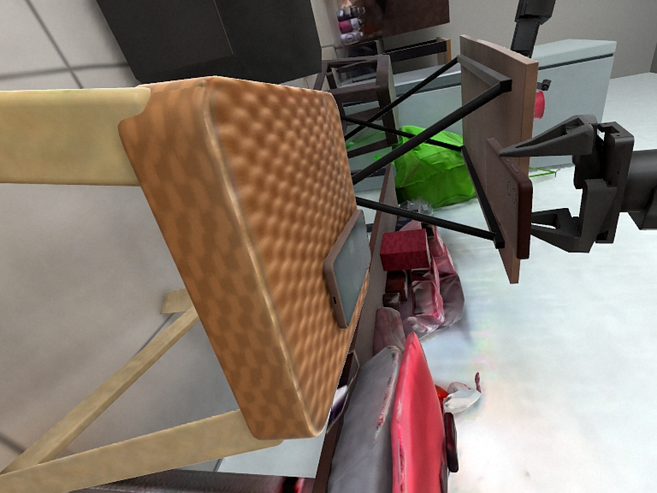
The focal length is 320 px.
| the dark red box seen at (398,245) real width (millimeters) | 137 |
| more remote of the red bag seen at (384,457) and the stool seen at (202,167) | red bag |
| far object the dark red box seen at (398,245) vs the smartphone | dark red box |
